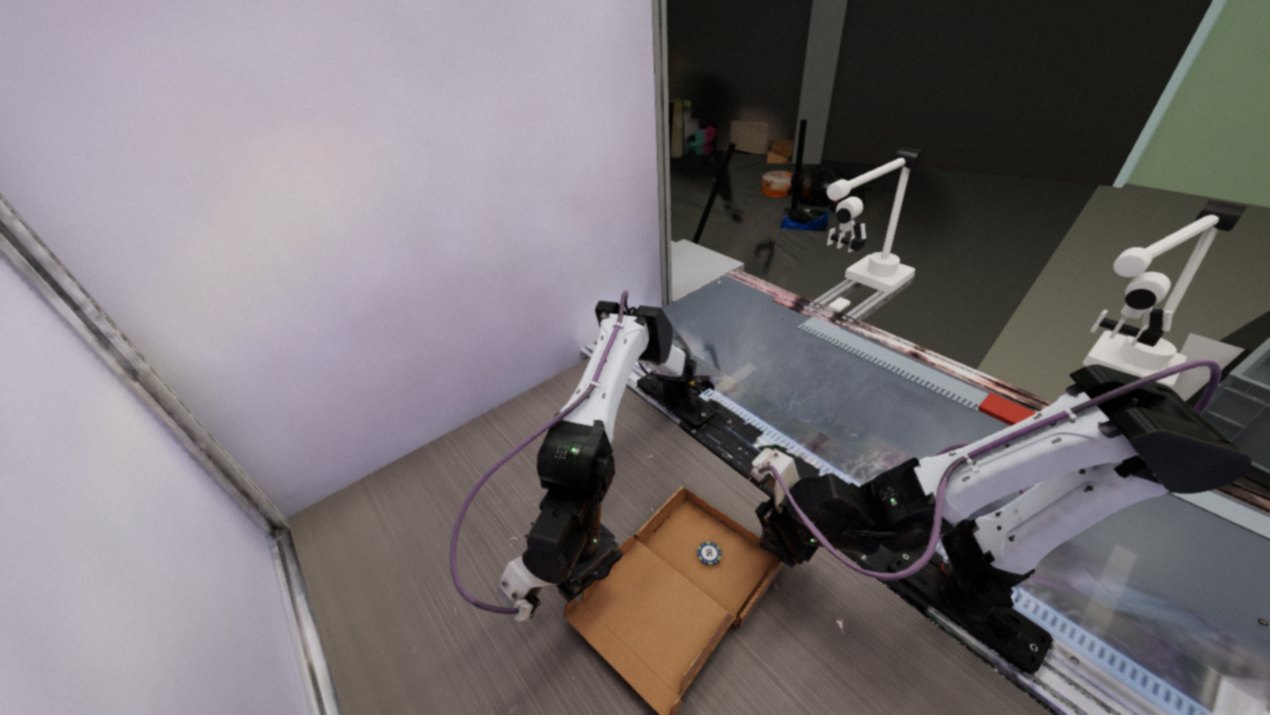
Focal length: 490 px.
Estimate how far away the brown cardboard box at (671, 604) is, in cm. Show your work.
Actual size ≈ 29.8 cm
Edge pixels: (613, 667), (743, 527)
Size in pixels = √((743 − 613)² + (667 − 527)²) = 191 px
Depth = focal length × actual size ÷ size in pixels = 490 × 29.8 ÷ 191 = 76.5 cm
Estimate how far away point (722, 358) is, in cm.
119.9
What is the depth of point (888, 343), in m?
1.213
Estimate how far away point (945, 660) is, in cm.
66.4
